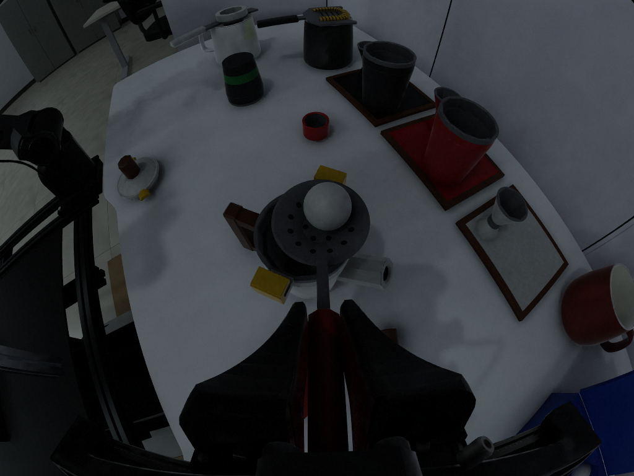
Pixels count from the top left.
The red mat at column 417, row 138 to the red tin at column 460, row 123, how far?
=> 2.9in or so.
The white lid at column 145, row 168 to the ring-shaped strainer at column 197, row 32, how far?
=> 10.7in or so.
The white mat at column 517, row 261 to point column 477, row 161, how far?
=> 5.1in or so.
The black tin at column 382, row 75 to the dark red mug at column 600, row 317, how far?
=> 15.1in or so.
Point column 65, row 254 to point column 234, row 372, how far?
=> 69.2in or so.
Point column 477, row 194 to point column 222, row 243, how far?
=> 12.6in or so.
